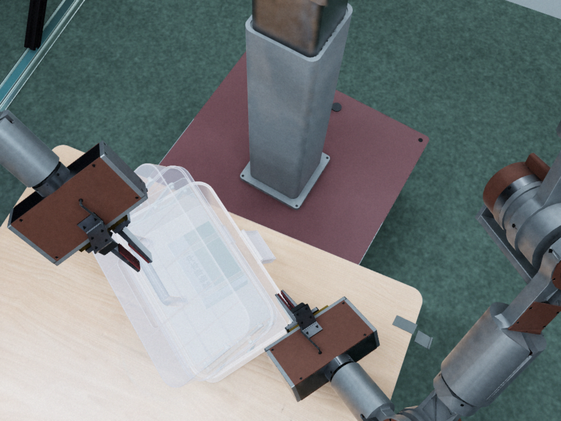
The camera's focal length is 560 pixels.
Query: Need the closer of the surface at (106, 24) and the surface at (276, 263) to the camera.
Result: The surface at (276, 263)
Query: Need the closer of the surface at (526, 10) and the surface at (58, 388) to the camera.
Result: The surface at (58, 388)
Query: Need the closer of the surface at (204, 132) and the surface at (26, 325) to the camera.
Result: The surface at (26, 325)
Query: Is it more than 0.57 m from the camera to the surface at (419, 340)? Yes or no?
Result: Yes
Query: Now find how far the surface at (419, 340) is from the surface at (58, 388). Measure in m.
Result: 0.649 m
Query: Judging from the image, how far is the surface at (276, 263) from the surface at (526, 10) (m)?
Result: 1.664 m
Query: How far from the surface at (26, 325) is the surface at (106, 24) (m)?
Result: 1.359 m
